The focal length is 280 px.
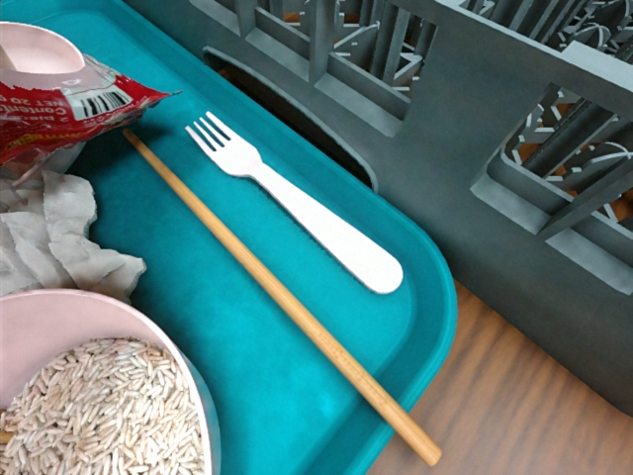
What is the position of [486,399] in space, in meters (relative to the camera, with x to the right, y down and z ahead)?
(0.076, 0.073, 0.126)

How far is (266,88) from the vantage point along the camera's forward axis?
193 mm

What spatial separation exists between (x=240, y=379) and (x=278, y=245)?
0.217 feet

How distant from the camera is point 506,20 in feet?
0.38

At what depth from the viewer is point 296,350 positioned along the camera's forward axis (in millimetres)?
129

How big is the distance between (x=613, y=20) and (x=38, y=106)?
0.39m

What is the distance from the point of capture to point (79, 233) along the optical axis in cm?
14.0

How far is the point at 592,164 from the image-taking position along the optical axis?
14.4cm

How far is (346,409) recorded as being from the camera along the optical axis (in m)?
0.12

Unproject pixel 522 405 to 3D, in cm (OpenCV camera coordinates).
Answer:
(9.2, 7.5, 12.5)

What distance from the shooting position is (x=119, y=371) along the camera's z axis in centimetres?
11.0

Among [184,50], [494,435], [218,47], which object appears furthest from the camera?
[184,50]

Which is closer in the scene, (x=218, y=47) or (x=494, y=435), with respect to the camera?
(x=494, y=435)

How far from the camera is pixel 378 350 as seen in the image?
0.425 ft

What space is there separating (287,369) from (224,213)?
0.297 ft

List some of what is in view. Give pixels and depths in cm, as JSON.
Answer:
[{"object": "wooden chopstick", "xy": [423, 448], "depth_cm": 9.4}, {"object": "pink bowl", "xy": [25, 332], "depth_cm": 10.4}, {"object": "white fork", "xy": [241, 164], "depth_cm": 17.4}, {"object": "red snack wrapper", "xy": [26, 98], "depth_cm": 14.6}]

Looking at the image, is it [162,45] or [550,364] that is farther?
[162,45]

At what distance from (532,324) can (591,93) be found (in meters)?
0.10
